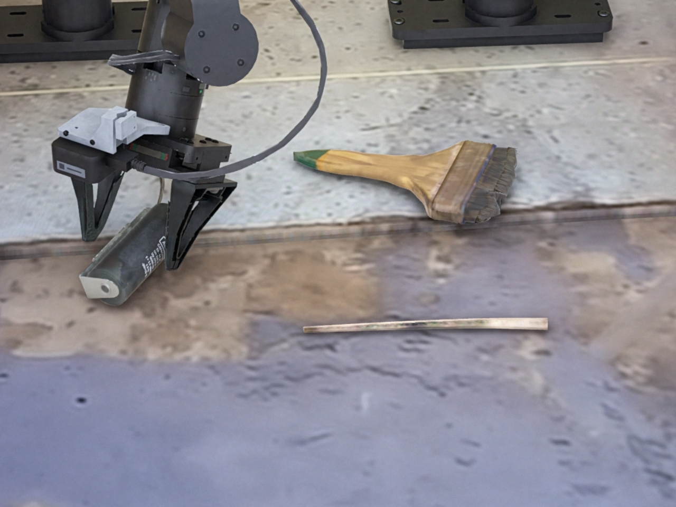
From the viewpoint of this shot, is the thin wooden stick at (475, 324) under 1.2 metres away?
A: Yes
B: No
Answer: B
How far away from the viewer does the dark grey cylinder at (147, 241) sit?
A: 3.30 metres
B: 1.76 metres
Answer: B
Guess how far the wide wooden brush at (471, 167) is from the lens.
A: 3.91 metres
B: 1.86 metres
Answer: B
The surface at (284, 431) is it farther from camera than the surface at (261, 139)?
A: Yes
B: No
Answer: B
